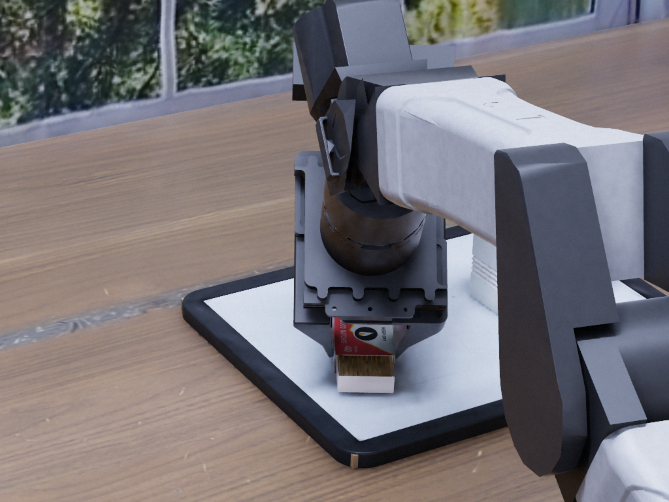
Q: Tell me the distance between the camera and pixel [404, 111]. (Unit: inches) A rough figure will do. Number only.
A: 38
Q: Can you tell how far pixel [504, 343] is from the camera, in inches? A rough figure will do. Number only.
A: 32
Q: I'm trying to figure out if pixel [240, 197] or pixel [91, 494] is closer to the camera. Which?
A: pixel [91, 494]
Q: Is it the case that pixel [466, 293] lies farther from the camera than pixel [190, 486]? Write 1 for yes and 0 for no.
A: 1
